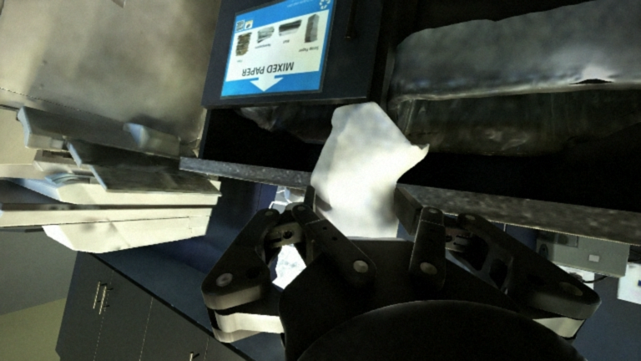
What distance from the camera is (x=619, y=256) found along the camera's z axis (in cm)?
54.2

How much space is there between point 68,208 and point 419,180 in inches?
46.74

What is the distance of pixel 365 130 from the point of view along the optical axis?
11.7 cm

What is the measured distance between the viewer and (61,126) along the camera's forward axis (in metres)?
0.483

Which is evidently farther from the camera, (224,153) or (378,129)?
(224,153)

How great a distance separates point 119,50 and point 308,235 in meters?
0.934

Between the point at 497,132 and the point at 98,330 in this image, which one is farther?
the point at 98,330

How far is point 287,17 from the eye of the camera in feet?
1.458

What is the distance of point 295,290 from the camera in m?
0.071

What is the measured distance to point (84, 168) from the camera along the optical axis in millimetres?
442

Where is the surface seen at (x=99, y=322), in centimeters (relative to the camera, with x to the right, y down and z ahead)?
(-130.1, 83.9, 117.1)

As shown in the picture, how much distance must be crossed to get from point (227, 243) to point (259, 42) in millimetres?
1160

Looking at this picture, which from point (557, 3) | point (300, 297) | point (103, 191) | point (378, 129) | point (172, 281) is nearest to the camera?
point (300, 297)

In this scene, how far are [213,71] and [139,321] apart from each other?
129.1 centimetres

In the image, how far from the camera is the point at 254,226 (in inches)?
4.07

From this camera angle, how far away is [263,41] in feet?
1.536

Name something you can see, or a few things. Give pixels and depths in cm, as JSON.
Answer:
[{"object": "printer tray", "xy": [143, 184], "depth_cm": 48.9}]

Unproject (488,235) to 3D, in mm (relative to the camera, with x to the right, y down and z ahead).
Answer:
(85, 27, 100)
